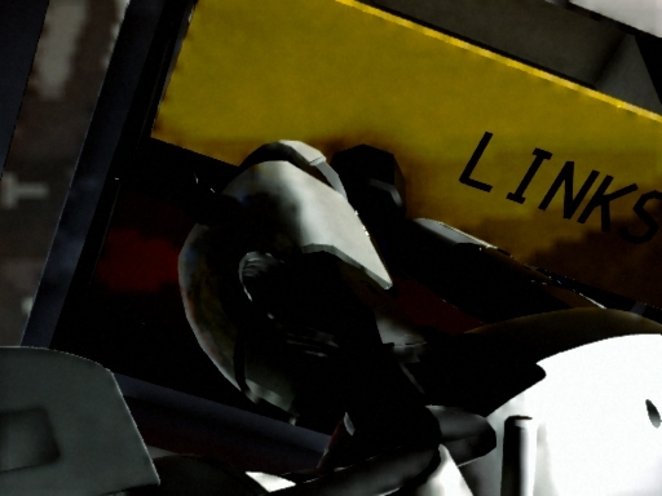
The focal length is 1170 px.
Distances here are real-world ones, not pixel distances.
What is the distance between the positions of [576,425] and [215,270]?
3.06 inches

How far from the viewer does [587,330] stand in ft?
0.700

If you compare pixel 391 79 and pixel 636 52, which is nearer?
pixel 391 79

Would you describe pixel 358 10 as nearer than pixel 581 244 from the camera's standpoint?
Yes

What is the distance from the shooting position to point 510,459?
0.137 meters

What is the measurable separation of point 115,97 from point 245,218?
142 mm

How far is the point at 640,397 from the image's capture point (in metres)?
0.197

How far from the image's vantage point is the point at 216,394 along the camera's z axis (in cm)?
46.9

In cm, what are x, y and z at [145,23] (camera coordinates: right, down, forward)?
(-5.4, -6.5, 34.0)

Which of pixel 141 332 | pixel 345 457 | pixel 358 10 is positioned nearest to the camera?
pixel 345 457

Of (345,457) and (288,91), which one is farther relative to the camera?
(288,91)

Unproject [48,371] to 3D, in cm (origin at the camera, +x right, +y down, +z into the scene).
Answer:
(-3.4, 1.5, 14.1)

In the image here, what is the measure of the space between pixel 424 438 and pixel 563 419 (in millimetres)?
53

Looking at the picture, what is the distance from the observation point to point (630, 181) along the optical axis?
32.7cm

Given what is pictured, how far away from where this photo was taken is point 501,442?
18.0cm

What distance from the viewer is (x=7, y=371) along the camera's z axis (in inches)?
5.43

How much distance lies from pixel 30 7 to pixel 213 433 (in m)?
0.327

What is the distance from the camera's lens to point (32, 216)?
14.04 inches

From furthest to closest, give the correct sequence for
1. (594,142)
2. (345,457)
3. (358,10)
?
(594,142) > (358,10) > (345,457)

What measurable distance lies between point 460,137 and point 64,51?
4.38 inches

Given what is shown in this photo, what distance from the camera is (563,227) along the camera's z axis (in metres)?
0.337

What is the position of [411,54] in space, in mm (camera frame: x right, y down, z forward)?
(21, -50, 305)

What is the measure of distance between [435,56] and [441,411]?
0.596 ft
